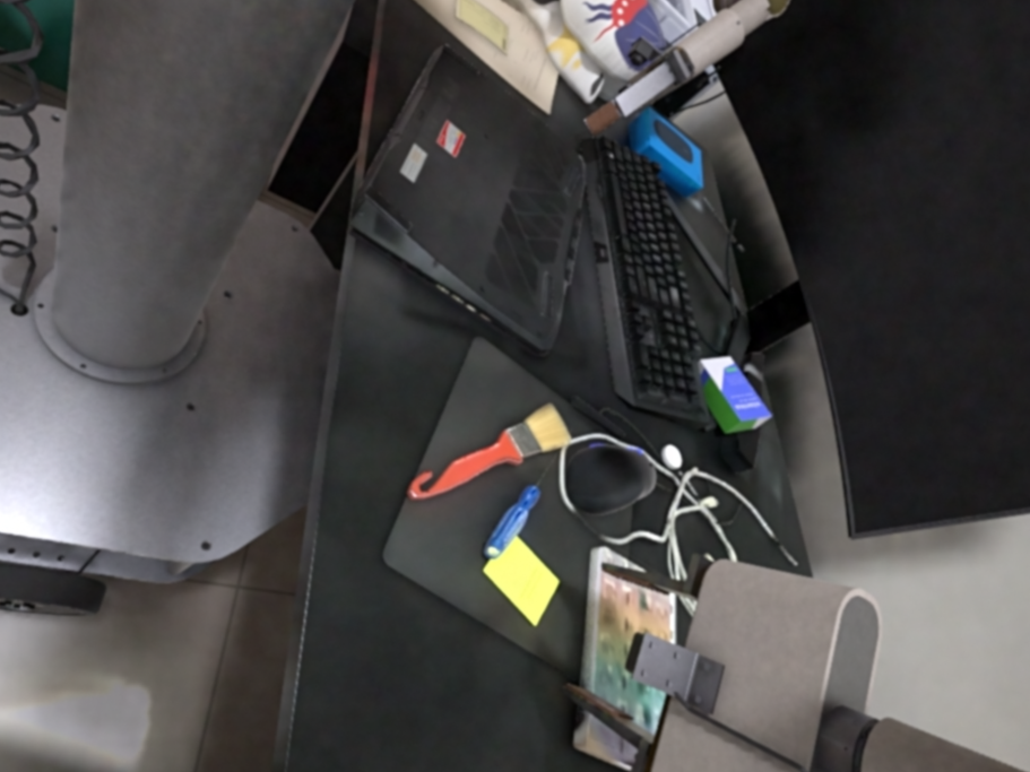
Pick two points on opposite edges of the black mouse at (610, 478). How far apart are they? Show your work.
Physical size ≈ 6.6 cm
Edge pixels: (610, 445), (610, 512)
Apparent size = 512 − 445 = 67 px
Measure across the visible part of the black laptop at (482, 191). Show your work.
Physical size ≈ 25.6 cm
Edge pixels: (390, 130), (575, 254)
Apparent size = √((575 − 390)² + (254 − 130)²) = 223 px
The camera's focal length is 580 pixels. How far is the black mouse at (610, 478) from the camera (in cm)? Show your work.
Distance = focal length × physical size ÷ apparent size = 580 × 6.6 ÷ 67 = 57.1 cm
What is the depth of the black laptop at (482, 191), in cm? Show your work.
Distance = focal length × physical size ÷ apparent size = 580 × 25.6 ÷ 223 = 66.6 cm
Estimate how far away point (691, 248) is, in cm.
95.0
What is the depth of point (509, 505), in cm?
52.2
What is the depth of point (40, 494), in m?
0.64
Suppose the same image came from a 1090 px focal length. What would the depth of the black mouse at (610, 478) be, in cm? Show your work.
Distance = focal length × physical size ÷ apparent size = 1090 × 6.6 ÷ 67 = 107.4 cm
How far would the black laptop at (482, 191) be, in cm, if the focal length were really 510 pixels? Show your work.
Distance = focal length × physical size ÷ apparent size = 510 × 25.6 ÷ 223 = 58.5 cm
